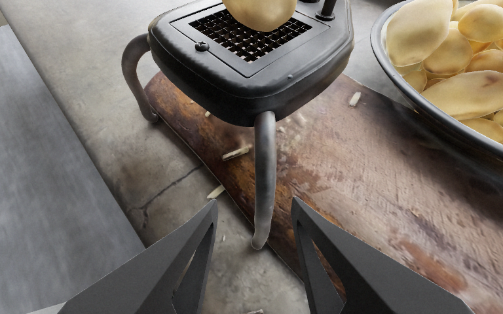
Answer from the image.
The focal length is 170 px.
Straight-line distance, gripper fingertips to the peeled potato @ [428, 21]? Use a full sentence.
Measured at the fingertips, my distance to the peeled potato @ [428, 21] is 38.9 centimetres.
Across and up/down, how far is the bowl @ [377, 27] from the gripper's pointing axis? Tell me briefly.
It's 23.2 centimetres to the right and 15.4 centimetres up.
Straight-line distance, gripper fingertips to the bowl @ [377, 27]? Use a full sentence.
Measured at the fingertips, my distance to the bowl is 40.9 centimetres.
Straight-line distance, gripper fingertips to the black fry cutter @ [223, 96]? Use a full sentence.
Measured at the fingertips, my distance to the black fry cutter is 8.6 centimetres.
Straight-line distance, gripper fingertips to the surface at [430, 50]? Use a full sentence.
Measured at the fingertips, my distance to the surface at [430, 50] is 37.5 centimetres.
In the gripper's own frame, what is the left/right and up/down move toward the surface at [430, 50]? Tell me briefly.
Go 28.0 centimetres to the right and 11.1 centimetres up.
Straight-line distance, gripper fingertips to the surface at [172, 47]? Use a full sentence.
Measured at the fingertips, my distance to the surface at [172, 47] is 15.9 centimetres.
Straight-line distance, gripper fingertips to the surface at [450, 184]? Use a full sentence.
Measured at the fingertips, my distance to the surface at [450, 184] is 28.0 centimetres.
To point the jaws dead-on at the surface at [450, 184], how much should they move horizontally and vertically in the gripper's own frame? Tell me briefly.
Move 25.9 centimetres to the right and 5.1 centimetres down.
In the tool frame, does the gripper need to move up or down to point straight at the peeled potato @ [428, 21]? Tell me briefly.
Go up.
